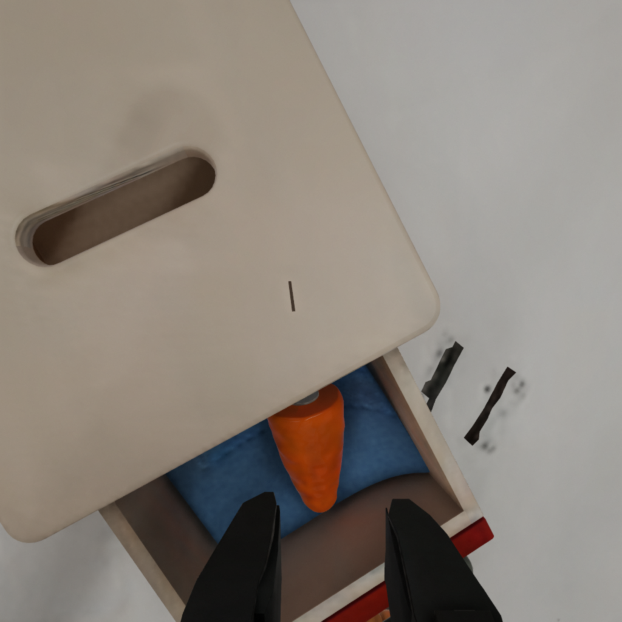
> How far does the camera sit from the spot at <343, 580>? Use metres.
roughly 0.17 m
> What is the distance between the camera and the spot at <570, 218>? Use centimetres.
roughly 27 cm
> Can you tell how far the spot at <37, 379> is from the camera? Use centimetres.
roughly 13 cm
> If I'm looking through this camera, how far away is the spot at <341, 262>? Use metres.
roughly 0.14 m
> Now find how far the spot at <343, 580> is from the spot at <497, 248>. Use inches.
roughly 8 in
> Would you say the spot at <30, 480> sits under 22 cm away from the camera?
yes
